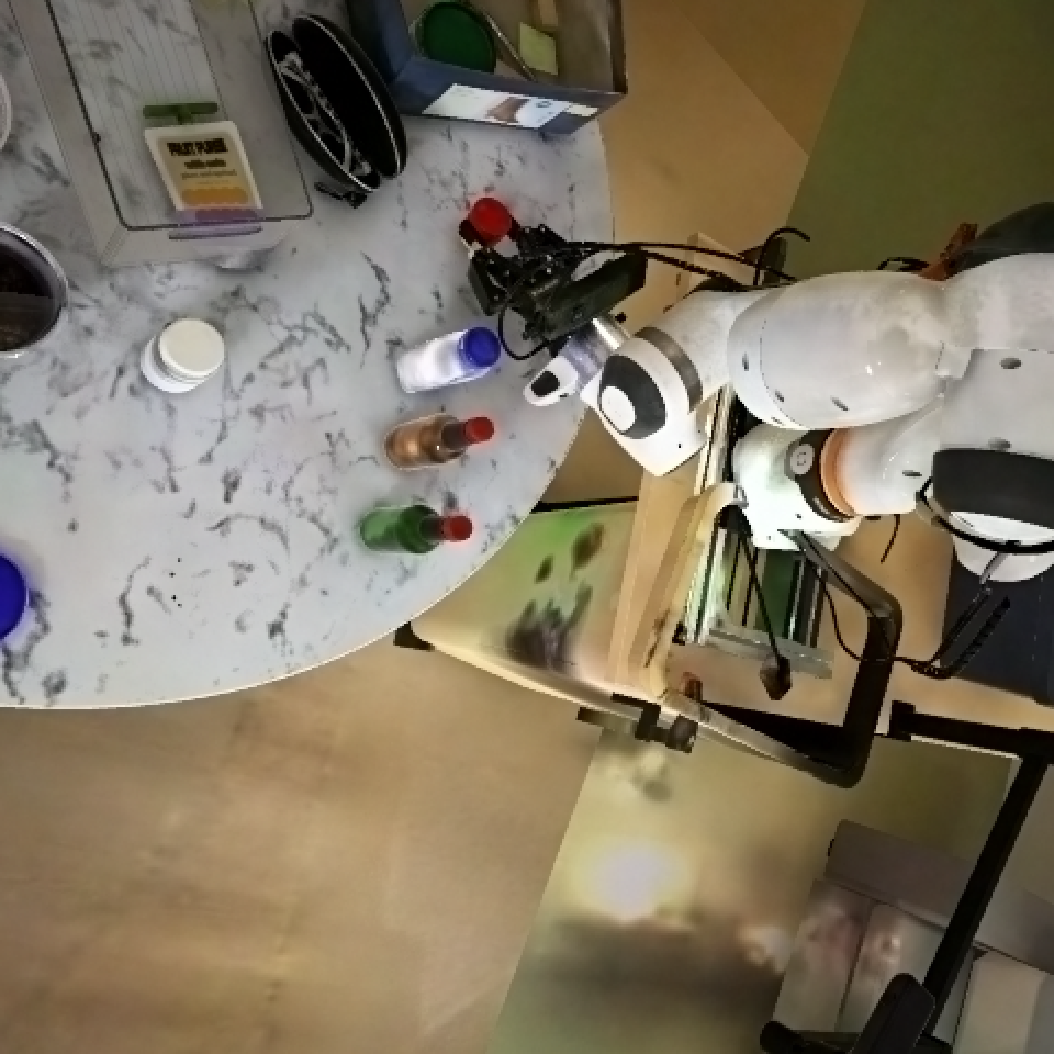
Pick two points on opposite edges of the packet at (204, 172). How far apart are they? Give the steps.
Real size ≈ 7.7 cm
Opposite edges: (167, 185), (247, 158)
Apparent size = sqrt((247 - 167)^2 + (185 - 158)^2) = 84 px
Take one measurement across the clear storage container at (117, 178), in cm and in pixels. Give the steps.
Real size ≈ 18.4 cm
Opposite edges: (59, 148), (276, 83)
Apparent size = sqrt((276 - 59)^2 + (148 - 83)^2) = 227 px
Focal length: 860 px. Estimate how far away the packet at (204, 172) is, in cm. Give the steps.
Depth = focal length * real size / apparent size = 860 * 7.7 / 84 = 78.8 cm
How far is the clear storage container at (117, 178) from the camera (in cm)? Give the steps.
Depth = focal length * real size / apparent size = 860 * 18.4 / 227 = 69.7 cm
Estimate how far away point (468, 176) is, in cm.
98.5
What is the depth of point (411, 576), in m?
0.933
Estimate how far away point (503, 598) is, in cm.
135.2
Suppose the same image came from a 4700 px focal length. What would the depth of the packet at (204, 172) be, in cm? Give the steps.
Depth = focal length * real size / apparent size = 4700 * 7.7 / 84 = 430.8 cm
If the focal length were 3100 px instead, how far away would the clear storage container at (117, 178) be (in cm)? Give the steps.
Depth = focal length * real size / apparent size = 3100 * 18.4 / 227 = 251.3 cm
